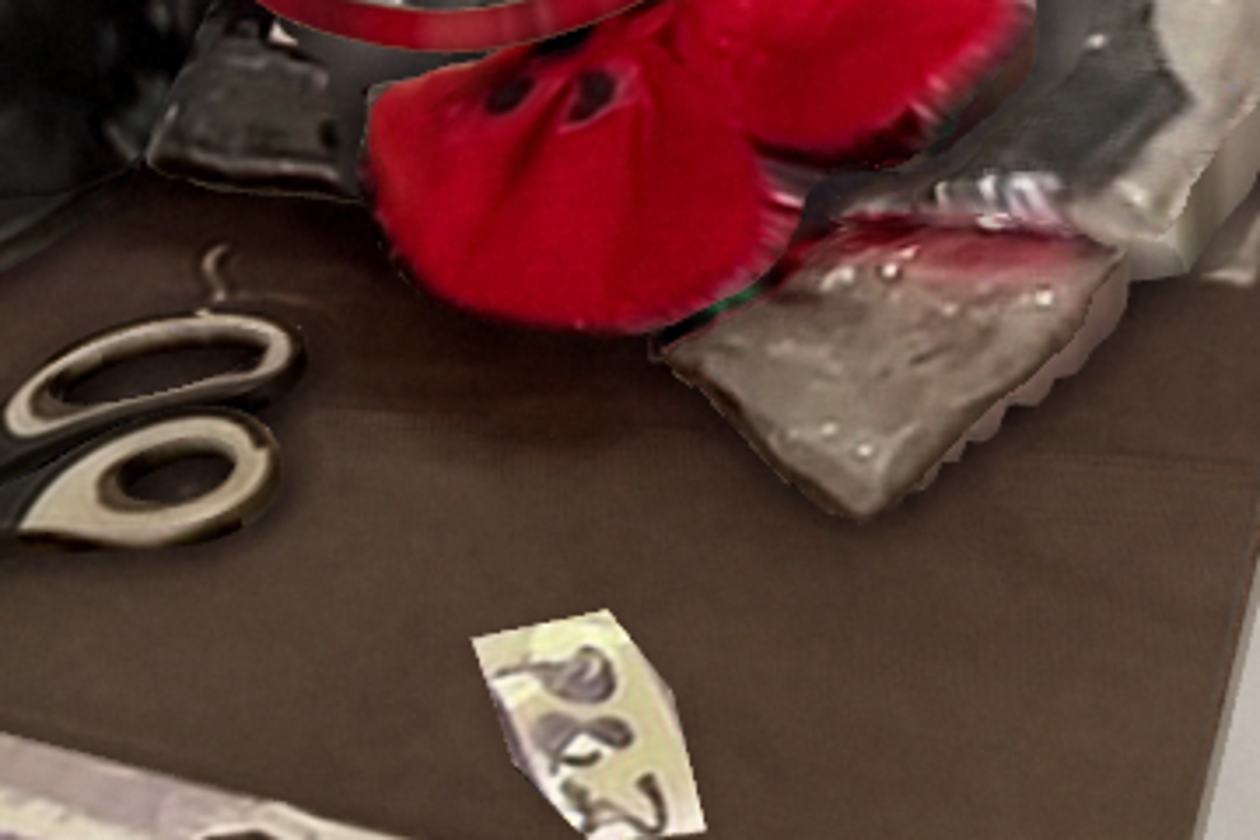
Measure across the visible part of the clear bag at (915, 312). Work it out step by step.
True span: about 8.6 cm
Edges: (746, 440), (1030, 227)
Span in pixels = sqrt((1030 - 746)^2 + (440 - 227)^2) = 355 px
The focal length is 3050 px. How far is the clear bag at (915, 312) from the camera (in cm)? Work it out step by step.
Depth = focal length * true span / span in pixels = 3050 * 8.6 / 355 = 73.9 cm
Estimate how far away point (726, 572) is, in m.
0.697
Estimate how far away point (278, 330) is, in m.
0.754
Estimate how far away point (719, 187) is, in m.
0.720
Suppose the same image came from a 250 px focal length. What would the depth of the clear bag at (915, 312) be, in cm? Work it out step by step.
Depth = focal length * true span / span in pixels = 250 * 8.6 / 355 = 6.1 cm
